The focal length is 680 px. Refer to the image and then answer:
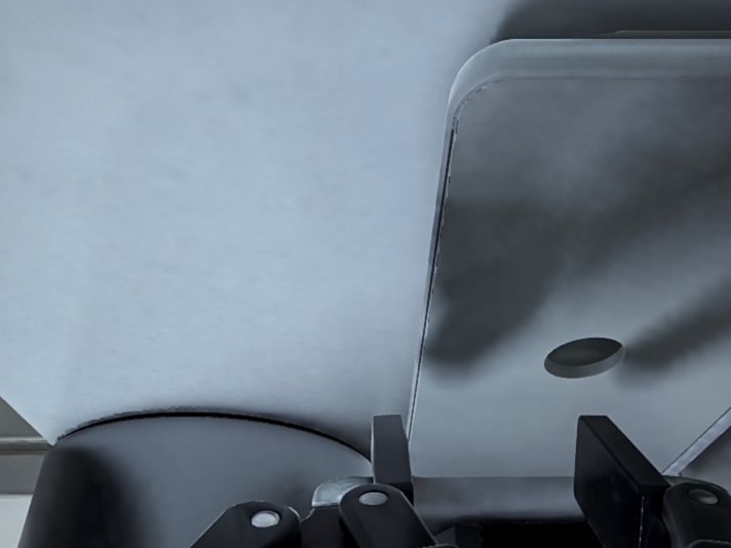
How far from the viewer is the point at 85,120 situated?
0.14 metres

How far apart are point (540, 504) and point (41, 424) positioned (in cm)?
24.2

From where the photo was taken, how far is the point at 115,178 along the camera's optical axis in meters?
0.15

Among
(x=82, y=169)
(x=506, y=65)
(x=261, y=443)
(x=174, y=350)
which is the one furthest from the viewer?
(x=261, y=443)

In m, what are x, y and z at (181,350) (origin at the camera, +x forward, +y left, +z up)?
(0.214, 0.058, -0.024)

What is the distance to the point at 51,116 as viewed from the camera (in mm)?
135

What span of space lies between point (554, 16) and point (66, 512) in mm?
222

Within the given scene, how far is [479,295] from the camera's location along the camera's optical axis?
0.15 metres

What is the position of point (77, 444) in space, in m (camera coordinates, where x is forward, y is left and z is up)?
(0.253, 0.107, -0.064)

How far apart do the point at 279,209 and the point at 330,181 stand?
15mm

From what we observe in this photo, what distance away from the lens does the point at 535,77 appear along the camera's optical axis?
0.10 m

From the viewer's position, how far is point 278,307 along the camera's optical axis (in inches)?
7.63

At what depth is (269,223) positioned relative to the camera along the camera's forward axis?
16.3cm

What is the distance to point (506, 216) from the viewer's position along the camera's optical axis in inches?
4.91

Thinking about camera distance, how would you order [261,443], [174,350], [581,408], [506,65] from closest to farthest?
1. [506,65]
2. [581,408]
3. [174,350]
4. [261,443]

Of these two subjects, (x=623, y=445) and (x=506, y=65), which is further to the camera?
(x=623, y=445)

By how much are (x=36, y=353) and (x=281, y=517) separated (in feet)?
0.46

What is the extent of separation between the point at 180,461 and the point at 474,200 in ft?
0.54

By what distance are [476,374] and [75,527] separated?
0.495 ft

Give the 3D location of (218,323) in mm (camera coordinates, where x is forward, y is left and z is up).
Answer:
(201, 43, -15)

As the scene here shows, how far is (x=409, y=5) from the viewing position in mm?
116

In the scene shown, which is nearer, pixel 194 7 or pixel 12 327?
pixel 194 7

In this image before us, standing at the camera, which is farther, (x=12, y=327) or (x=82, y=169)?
(x=12, y=327)
